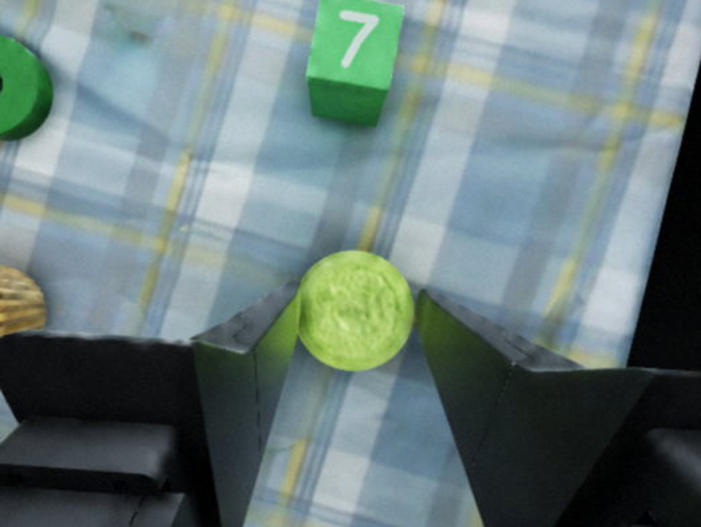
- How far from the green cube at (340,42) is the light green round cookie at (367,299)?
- roughly 9.1 cm
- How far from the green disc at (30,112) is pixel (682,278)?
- roughly 71.4 cm
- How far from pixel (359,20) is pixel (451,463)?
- roughly 18.4 cm
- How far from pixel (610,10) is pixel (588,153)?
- roughly 6.3 cm
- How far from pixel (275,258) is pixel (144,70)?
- roughly 10.5 cm
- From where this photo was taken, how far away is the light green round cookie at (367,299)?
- The camera is 11.3 cm from the light green round cookie at (367,299).
